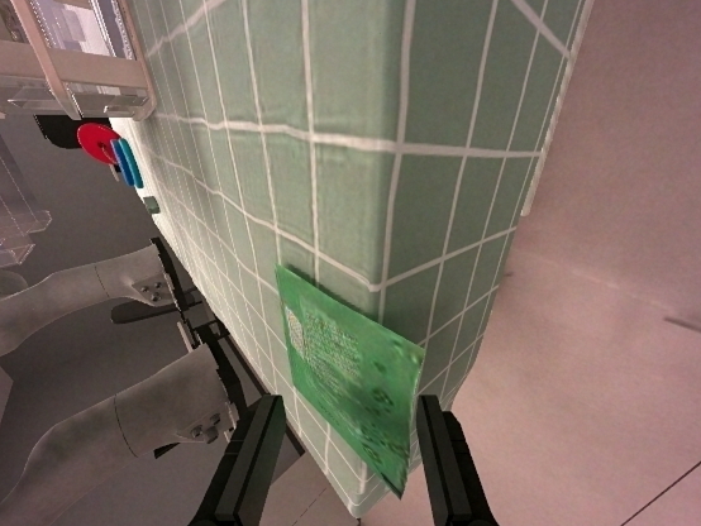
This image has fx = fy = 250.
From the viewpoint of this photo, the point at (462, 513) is 0.071 m away.
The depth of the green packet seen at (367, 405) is 0.109 m.
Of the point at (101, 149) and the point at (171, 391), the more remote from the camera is the point at (101, 149).
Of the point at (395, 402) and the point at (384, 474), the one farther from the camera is the point at (384, 474).
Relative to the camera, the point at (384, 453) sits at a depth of 0.117 m.
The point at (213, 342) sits 0.530 m from the camera.
